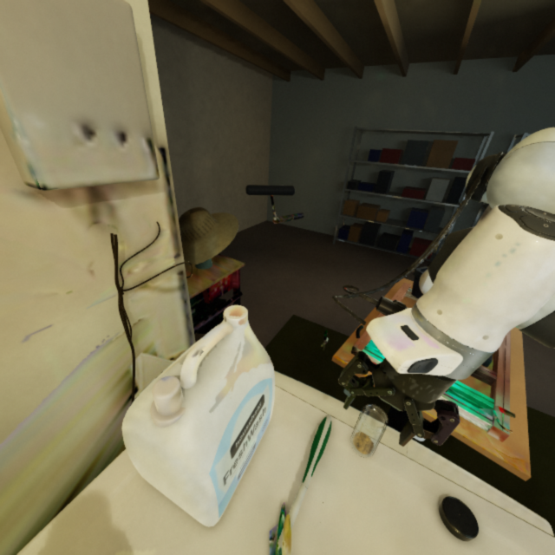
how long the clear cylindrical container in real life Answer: 10.5cm.
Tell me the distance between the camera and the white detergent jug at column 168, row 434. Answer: 29.1cm.
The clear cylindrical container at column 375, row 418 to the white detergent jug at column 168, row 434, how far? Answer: 37.0cm.
